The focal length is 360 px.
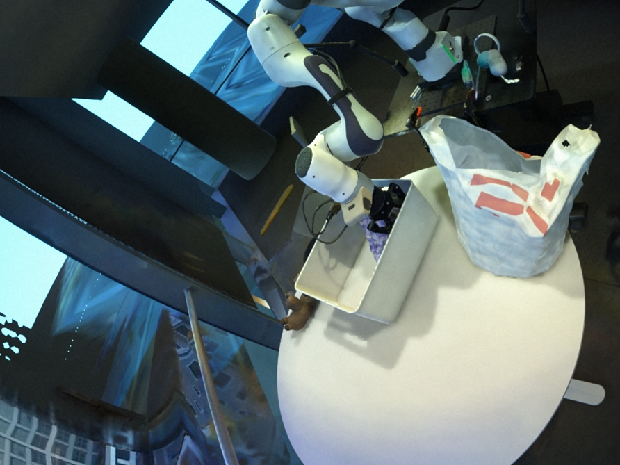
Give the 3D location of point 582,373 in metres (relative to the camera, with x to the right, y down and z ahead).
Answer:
(1.007, 0.534, 1.016)

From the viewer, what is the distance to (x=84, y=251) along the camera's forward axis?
1.529 m

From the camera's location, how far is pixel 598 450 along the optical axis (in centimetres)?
81.7

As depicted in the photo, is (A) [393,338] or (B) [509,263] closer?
(B) [509,263]

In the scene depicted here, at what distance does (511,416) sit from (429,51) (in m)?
1.025

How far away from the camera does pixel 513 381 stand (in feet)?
2.013

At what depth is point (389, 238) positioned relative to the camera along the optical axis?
34.24 inches

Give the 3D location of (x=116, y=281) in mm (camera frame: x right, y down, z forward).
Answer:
(-972, 254, 1641)

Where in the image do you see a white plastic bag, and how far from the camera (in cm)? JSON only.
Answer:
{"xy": [520, 217], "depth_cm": 60.7}

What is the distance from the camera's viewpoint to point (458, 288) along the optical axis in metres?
0.834

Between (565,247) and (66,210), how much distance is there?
6.339ft

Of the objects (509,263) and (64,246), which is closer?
(509,263)

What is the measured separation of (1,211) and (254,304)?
4.909 feet

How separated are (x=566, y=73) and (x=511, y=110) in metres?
0.545

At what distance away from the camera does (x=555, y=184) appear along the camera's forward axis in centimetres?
56.0

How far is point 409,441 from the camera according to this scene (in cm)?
71.8

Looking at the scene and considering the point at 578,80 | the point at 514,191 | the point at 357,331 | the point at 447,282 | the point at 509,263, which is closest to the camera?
the point at 514,191

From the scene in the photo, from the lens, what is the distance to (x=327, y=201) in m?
0.902
